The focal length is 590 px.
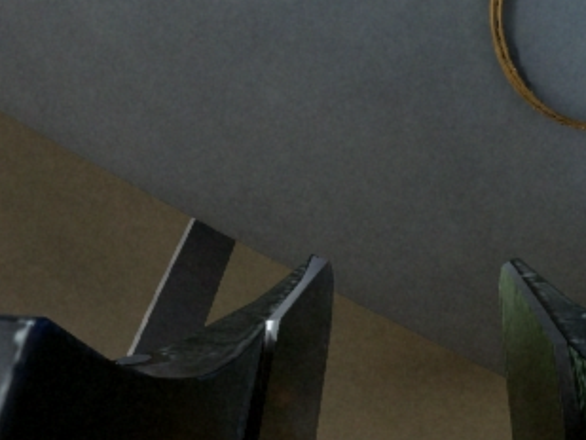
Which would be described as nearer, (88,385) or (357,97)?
(88,385)

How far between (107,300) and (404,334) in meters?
0.612

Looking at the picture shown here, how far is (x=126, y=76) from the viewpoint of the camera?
30.2 centimetres

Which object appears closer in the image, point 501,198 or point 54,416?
point 54,416

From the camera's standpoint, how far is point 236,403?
0.272 feet

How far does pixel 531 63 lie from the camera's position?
9.82 inches

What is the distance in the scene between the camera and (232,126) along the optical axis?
0.310 m

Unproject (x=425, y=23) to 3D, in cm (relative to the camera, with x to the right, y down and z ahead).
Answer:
(5.8, -8.9, 24.9)

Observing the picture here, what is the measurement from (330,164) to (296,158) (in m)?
0.019

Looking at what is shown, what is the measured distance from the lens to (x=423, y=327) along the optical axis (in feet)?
1.297

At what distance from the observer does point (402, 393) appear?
120.0 centimetres

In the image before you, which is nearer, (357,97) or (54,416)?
(54,416)

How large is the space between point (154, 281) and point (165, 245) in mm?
106

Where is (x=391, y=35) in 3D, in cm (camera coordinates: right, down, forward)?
(4.4, -8.5, 25.6)

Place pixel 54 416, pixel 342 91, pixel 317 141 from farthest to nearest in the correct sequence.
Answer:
1. pixel 317 141
2. pixel 342 91
3. pixel 54 416

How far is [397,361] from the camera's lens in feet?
3.724

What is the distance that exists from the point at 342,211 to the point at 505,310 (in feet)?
0.663

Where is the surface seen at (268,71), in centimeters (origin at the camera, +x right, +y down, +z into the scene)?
(-1.3, -7.3, 28.2)

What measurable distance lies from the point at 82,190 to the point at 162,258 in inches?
7.62

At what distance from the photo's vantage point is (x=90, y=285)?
45.84 inches

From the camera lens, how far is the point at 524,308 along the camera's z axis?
0.106 metres

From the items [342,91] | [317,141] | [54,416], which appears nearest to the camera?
[54,416]

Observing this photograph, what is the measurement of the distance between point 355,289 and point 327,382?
0.887 metres
